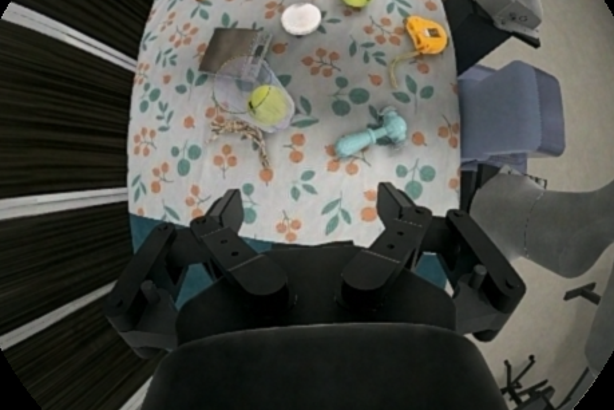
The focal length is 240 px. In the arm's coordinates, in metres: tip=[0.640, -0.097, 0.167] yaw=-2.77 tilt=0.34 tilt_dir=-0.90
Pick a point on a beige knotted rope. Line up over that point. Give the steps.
Beige knotted rope: pixel (236, 126)
Going straight down, the gripper lands at: (324, 179)
Offset right in the picture ≈ -0.149 m
Offset up in the picture ≈ 0.102 m
Picture right, in the arm's axes = (cos(yaw), sin(yaw)) = (cos(-2.77), sin(-2.77)) = (-0.932, -0.363)
Picture up, in the arm's axes = (-sin(yaw), cos(yaw)) = (0.363, -0.932)
Move = offset right × picture right + offset up × picture up = -0.149 × (-0.932, -0.363) + 0.102 × (0.363, -0.932) = (0.176, -0.041) m
Goal = tip + move = (0.640, -0.097) + (0.176, -0.041) = (0.816, -0.138) m
Distance to move = √(0.176² + (-0.041)²) = 0.181 m
Lined up already (within 0.02 m)? 0.181 ≥ 0.02, so no
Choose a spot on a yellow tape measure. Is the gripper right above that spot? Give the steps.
Yellow tape measure: pixel (424, 32)
Going straight down, the gripper lands at: (324, 179)
Offset right in the picture ≈ 0.200 m
Offset up in the picture ≈ 0.260 m
Picture right, in the arm's axes = (cos(yaw), sin(yaw)) = (cos(-2.77), sin(-2.77)) = (-0.932, -0.363)
Picture up, in the arm's axes = (-sin(yaw), cos(yaw)) = (0.363, -0.932)
Move = offset right × picture right + offset up × picture up = 0.200 × (-0.932, -0.363) + 0.260 × (0.363, -0.932) = (-0.092, -0.315) m
Goal = tip + move = (0.640, -0.097) + (-0.092, -0.315) = (0.548, -0.412) m
Distance to move = √((-0.092)² + (-0.315)²) = 0.328 m
Lined up (within 0.02 m)? 0.328 ≥ 0.02, so no
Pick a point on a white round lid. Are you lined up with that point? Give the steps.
White round lid: pixel (301, 24)
Going straight down, the gripper lands at: (324, 179)
Offset right in the picture ≈ -0.025 m
Offset up in the picture ≈ 0.294 m
Picture right, in the arm's axes = (cos(yaw), sin(yaw)) = (cos(-2.77), sin(-2.77)) = (-0.932, -0.363)
Picture up, in the arm's axes = (-sin(yaw), cos(yaw)) = (0.363, -0.932)
Move = offset right × picture right + offset up × picture up = -0.025 × (-0.932, -0.363) + 0.294 × (0.363, -0.932) = (0.130, -0.265) m
Goal = tip + move = (0.640, -0.097) + (0.130, -0.265) = (0.770, -0.362) m
Distance to move = √(0.130² + (-0.265)²) = 0.295 m
Lined up (within 0.02 m)? 0.295 ≥ 0.02, so no
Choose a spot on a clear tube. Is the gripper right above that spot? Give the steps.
Clear tube: pixel (248, 70)
Going straight down, the gripper lands at: (324, 179)
Offset right in the picture ≈ -0.092 m
Offset up in the picture ≈ 0.160 m
Picture right, in the arm's axes = (cos(yaw), sin(yaw)) = (cos(-2.77), sin(-2.77)) = (-0.932, -0.363)
Picture up, in the arm's axes = (-sin(yaw), cos(yaw)) = (0.363, -0.932)
Move = offset right × picture right + offset up × picture up = -0.092 × (-0.932, -0.363) + 0.160 × (0.363, -0.932) = (0.144, -0.116) m
Goal = tip + move = (0.640, -0.097) + (0.144, -0.116) = (0.784, -0.213) m
Distance to move = √(0.144² + (-0.116)²) = 0.185 m
Lined up (within 0.02 m)? 0.185 ≥ 0.02, so no
